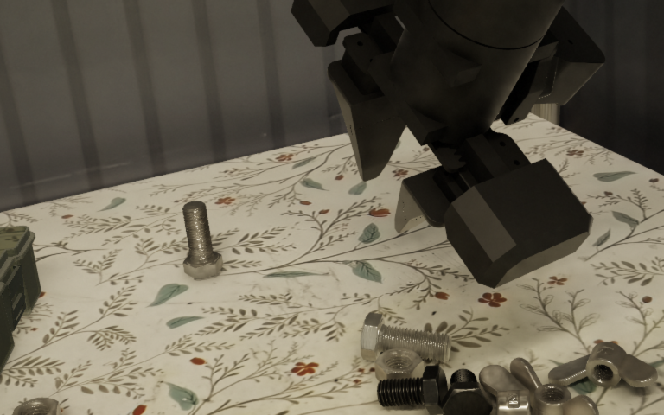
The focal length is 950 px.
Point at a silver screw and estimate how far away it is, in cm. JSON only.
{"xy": [435, 346], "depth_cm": 52.0}
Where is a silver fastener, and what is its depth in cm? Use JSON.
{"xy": [596, 366], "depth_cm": 50.0}
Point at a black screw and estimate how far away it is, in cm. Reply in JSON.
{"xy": [427, 395], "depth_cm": 47.5}
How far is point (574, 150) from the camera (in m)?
0.786
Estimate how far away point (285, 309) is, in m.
0.595
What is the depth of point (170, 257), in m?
0.674
